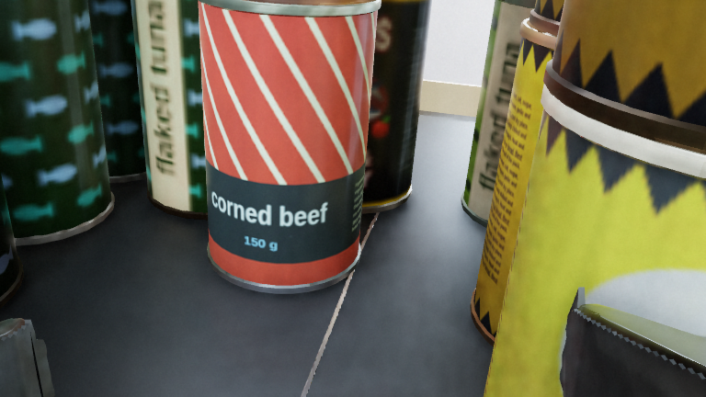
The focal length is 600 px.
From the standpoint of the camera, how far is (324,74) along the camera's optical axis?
0.162 m

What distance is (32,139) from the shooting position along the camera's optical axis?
0.630 ft

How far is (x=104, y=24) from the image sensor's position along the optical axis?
0.743 ft

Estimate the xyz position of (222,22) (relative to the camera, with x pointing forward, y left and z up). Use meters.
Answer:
(0.159, 0.035, 0.046)

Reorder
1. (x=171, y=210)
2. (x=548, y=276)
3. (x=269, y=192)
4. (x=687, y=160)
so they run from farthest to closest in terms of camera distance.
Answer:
1. (x=171, y=210)
2. (x=269, y=192)
3. (x=548, y=276)
4. (x=687, y=160)

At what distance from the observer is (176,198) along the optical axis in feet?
0.747

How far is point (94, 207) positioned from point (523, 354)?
0.563 ft

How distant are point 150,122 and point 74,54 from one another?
0.036m

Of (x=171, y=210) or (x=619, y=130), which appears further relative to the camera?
(x=171, y=210)

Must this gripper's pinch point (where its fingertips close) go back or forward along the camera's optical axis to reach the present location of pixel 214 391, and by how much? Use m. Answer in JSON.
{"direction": "forward", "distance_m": 0.073}

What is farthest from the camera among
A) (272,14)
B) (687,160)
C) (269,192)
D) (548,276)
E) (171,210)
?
(171,210)

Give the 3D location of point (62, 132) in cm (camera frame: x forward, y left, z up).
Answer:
(19.8, 9.6, 2.2)

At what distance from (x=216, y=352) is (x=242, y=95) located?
70 millimetres

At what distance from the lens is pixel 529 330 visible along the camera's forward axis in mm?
97

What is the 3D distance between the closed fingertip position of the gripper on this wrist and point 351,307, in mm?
110

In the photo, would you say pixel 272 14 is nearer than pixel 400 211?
Yes

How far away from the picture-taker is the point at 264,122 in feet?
0.542

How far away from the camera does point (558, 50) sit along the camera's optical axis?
3.50 inches

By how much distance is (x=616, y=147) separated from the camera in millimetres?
76

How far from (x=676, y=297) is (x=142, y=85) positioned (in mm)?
192

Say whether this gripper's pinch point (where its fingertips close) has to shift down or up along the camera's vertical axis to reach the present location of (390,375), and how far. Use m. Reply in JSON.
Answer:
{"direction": "down", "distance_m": 0.027}

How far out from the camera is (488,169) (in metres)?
0.231

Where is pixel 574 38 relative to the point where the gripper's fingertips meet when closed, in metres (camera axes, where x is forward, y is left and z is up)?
(0.005, -0.036, 0.042)

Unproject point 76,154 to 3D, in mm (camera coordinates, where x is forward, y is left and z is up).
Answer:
(205, 94, 15)

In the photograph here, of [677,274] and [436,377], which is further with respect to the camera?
[436,377]

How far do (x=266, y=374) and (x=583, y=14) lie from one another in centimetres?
11.7

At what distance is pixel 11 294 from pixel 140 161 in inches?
3.54
